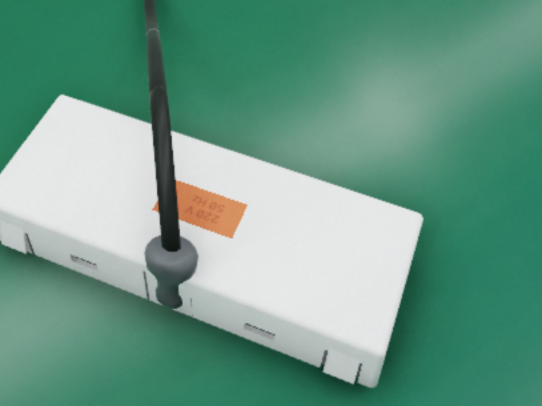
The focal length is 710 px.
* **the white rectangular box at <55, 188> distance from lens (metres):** 0.222
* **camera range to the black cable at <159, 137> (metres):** 0.197
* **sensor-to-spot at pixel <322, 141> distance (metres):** 0.271
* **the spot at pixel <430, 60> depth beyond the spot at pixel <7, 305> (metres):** 0.074
